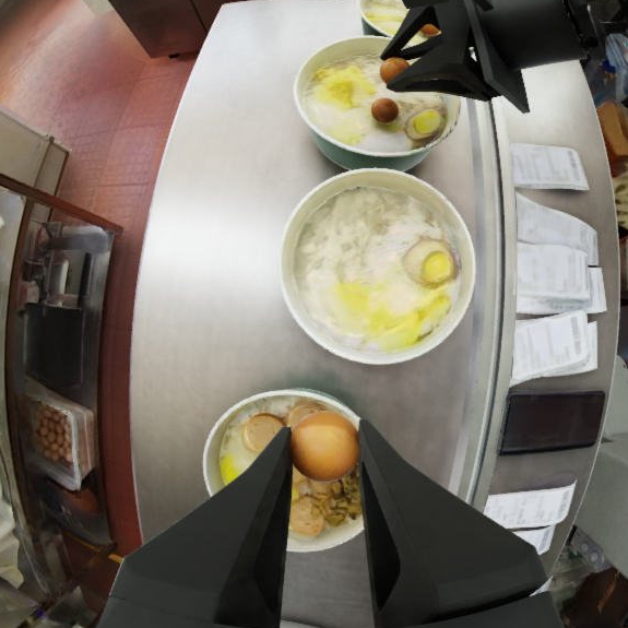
Q1. Estimate depth: the fish ball @ 328,460. In cm, please. Digits only.
A1. 10

Q2. Estimate depth: the point at 353,324. In cm, please. Digits only.
A2. 27

Q3. Estimate depth: the white ticket @ 536,218. In cm, please. Digits only.
A3. 30

Q4. Estimate depth: the green bowl @ 440,202. In cm, please. Digits only.
A4. 25

Q5. Estimate depth: the metal rail @ 495,260. In cm, please. Digits only.
A5. 29

Q6. Estimate depth: the point at 153,478. In cm, please. Digits only.
A6. 33

